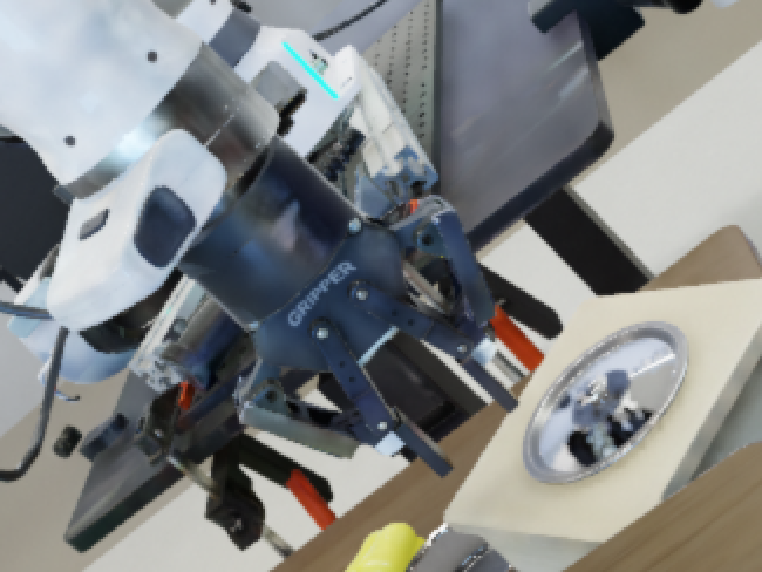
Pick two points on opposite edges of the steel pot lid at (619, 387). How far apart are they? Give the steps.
Real span: about 9.8 cm
Edges: (532, 475), (679, 328)
Apparent span = sqrt((679 - 532)^2 + (475 - 328)^2) = 208 px
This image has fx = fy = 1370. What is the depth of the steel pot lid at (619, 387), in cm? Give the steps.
Distance from the camera = focal length * real span / apparent span = 1370 * 9.8 / 208 = 64.5 cm
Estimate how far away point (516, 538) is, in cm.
63.4
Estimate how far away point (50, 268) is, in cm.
124.0
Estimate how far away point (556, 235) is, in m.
2.002
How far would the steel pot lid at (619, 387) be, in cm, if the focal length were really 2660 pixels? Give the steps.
Distance from the camera = focal length * real span / apparent span = 2660 * 9.8 / 208 = 125.3 cm
